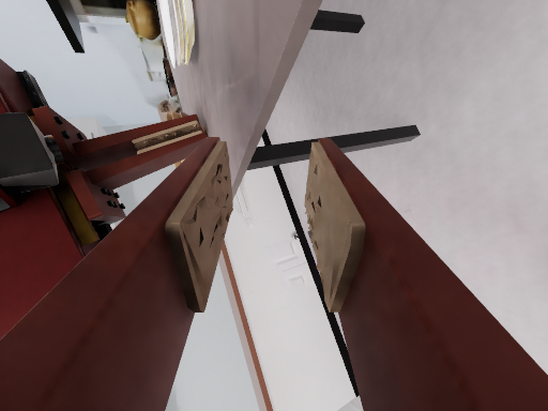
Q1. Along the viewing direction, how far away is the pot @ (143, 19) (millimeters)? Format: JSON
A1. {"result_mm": 1349}

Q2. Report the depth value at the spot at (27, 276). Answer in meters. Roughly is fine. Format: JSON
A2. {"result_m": 0.10}

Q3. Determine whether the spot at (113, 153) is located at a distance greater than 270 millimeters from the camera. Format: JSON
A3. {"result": false}

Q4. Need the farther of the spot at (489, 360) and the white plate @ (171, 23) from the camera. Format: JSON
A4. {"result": "white plate @ (171, 23)"}

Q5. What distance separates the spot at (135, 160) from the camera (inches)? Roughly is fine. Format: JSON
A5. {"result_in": 5}

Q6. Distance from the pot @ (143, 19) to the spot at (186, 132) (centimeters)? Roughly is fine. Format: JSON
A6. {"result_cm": 179}

